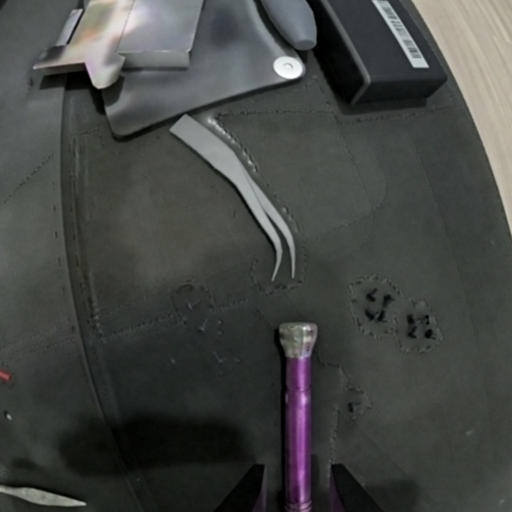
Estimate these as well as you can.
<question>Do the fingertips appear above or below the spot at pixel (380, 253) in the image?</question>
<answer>Below</answer>
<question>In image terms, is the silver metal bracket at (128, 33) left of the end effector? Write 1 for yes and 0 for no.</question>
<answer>1</answer>
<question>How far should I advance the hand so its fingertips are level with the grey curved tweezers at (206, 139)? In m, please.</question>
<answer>0.035 m</answer>
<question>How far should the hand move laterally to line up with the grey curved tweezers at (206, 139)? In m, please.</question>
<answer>Left 0.035 m</answer>
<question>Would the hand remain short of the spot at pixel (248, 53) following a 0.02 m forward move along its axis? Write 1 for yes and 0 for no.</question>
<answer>1</answer>
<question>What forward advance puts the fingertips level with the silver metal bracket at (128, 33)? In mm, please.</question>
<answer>28 mm</answer>
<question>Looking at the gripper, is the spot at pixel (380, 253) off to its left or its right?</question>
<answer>Right</answer>
